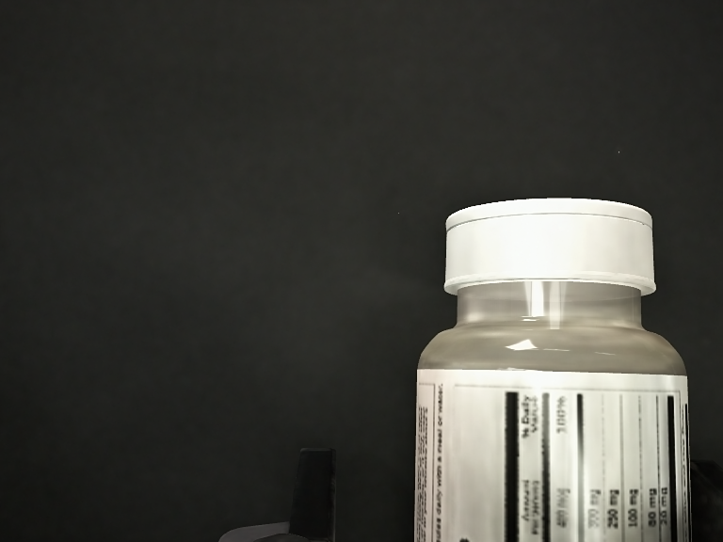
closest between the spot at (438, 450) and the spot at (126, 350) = the spot at (438, 450)
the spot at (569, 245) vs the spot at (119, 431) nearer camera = the spot at (569, 245)
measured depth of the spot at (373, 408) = 17.5cm
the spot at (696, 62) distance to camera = 18.9cm
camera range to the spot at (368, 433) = 17.5cm
